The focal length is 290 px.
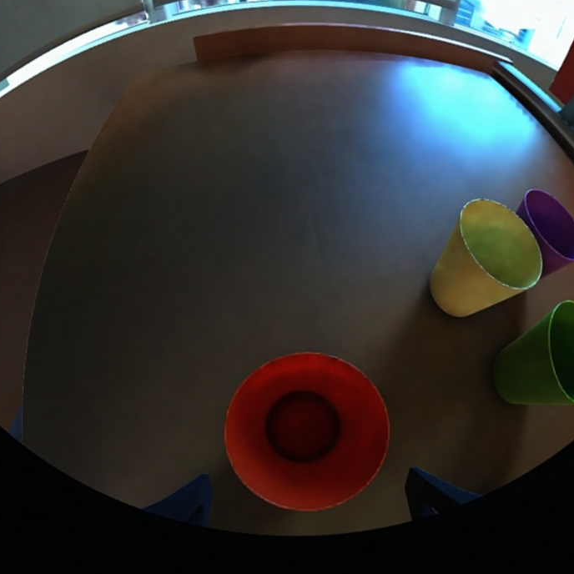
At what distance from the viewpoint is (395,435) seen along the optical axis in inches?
7.55

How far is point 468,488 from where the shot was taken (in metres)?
0.165

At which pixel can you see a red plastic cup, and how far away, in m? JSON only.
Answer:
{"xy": [287, 411], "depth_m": 0.203}

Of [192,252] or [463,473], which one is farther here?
[192,252]

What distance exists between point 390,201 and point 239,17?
1446mm

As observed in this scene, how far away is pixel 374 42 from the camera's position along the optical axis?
0.484 meters

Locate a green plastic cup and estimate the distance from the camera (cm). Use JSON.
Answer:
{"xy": [550, 370], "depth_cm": 12.7}

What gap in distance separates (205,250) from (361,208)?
0.162 metres

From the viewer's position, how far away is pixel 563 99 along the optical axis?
1.126ft

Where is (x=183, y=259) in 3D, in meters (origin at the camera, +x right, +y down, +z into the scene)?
(-0.098, -0.026, 0.263)

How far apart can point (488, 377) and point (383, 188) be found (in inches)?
8.74

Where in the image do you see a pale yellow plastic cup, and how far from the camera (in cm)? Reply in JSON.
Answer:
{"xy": [482, 264], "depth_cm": 22.8}

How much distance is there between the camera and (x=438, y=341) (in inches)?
8.76

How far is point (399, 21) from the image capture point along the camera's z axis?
96.3 centimetres

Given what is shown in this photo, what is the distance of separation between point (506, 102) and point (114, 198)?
0.804 metres

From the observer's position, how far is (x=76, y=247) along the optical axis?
0.276m

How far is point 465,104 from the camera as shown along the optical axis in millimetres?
407

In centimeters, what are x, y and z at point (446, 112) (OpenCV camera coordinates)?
(27.4, -30.3, 38.5)

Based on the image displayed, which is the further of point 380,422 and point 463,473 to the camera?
point 463,473

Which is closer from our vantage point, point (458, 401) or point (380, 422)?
point (380, 422)
